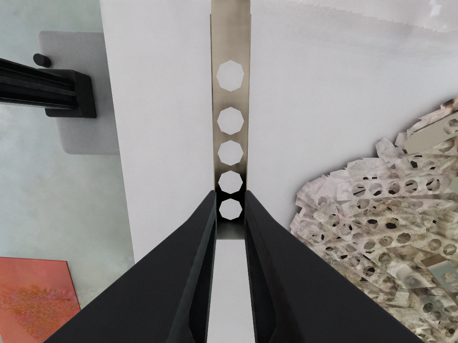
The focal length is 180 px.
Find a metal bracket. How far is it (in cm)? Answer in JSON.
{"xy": [237, 14], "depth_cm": 7.1}
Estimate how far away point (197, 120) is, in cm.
15.2
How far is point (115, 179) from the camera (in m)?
0.977
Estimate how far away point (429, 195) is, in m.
0.159
